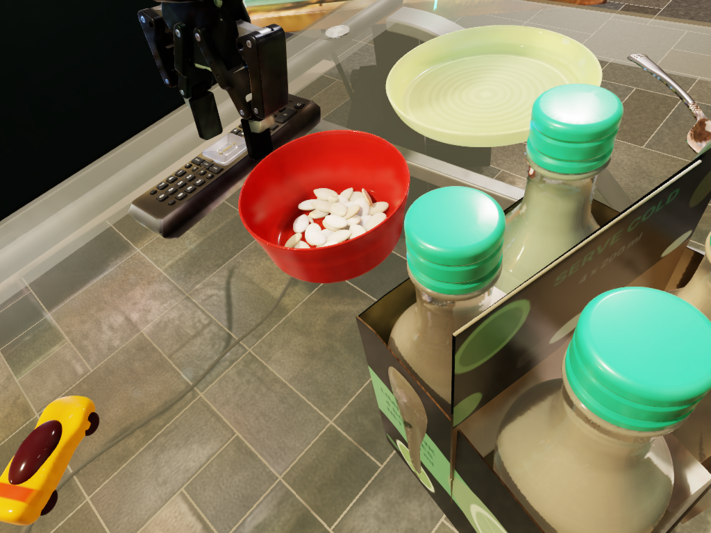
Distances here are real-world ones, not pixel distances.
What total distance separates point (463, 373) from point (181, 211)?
1.024ft

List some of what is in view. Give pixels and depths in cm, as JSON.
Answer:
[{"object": "small toy", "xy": [64, 427], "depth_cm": 27.3}, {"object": "green plate", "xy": [448, 107], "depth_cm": 44.5}, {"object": "red bowl", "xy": [330, 159], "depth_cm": 37.3}, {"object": "spoon", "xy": [696, 135], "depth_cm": 36.3}]

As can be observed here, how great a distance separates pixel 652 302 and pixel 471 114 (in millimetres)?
368

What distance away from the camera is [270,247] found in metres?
0.30

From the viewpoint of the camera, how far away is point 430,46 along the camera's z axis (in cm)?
49.3

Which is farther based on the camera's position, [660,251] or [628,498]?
[660,251]

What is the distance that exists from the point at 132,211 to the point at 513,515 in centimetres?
35.3

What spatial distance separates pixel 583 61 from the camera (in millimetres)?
436

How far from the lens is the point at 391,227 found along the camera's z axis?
30.6 cm

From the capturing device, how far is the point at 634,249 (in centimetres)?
13.7

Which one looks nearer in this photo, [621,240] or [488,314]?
[488,314]

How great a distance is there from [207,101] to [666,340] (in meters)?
0.41

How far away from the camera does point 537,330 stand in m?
0.13

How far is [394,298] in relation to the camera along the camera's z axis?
185mm

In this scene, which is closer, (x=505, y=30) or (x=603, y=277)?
(x=603, y=277)

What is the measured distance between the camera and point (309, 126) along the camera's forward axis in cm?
45.0

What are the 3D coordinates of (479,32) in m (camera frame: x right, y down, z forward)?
(0.128, -0.242, 0.493)

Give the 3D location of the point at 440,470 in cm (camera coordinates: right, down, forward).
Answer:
(3.4, 8.0, 18.8)
